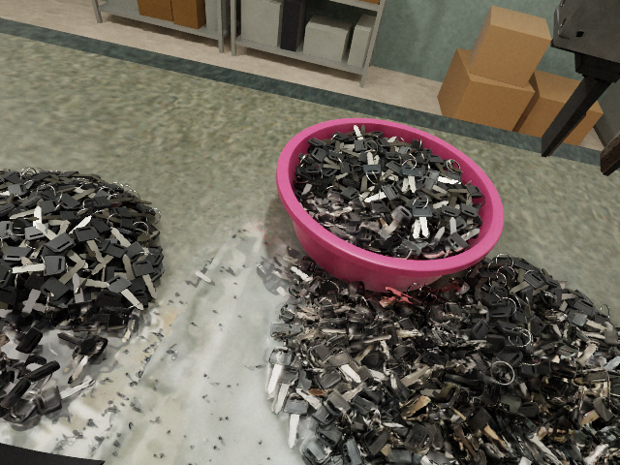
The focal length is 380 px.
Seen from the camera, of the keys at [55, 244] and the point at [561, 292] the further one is the point at [561, 292].
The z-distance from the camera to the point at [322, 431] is 386 millimetres.
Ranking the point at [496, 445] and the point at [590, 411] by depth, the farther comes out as the point at [590, 411].
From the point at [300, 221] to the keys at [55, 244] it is 285 millimetres.
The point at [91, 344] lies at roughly 411 millimetres from the camera.
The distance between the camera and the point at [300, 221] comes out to 465 millimetres.
